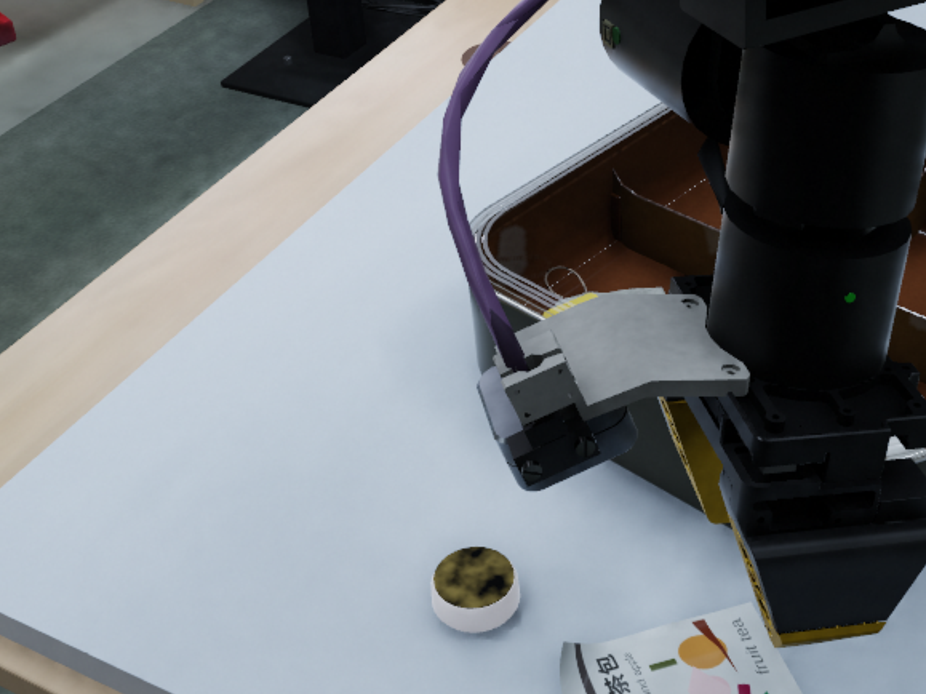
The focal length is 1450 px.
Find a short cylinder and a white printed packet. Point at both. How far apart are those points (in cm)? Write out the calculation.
Short cylinder: at (478, 602), depth ≈ 57.9 cm
White printed packet: at (651, 691), depth ≈ 54.8 cm
Offset across the image ≈ 7.1 cm
Depth offset = 57.9 - 54.8 = 3.1 cm
Distance = √(offset across the image² + depth offset²) = √(7.1² + 3.1²) = 7.7 cm
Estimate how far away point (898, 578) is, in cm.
44.4
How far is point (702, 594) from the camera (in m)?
0.594
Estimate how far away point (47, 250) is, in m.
1.897
